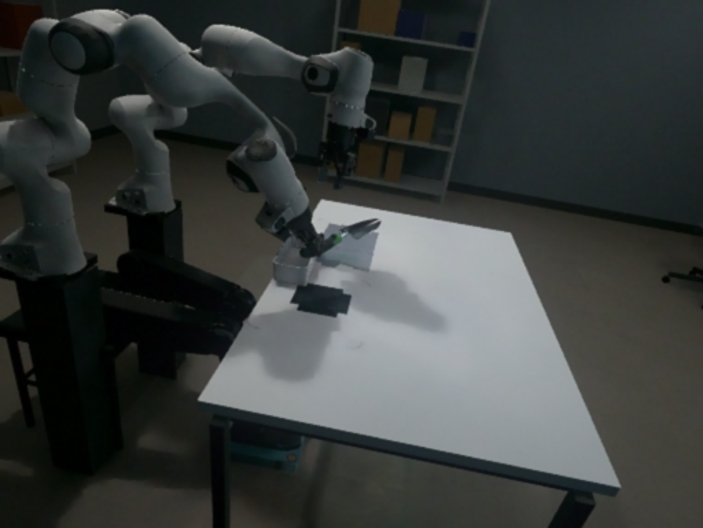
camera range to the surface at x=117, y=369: 6.6 ft
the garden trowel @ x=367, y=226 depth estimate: 4.4 ft
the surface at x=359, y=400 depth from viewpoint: 3.1 ft
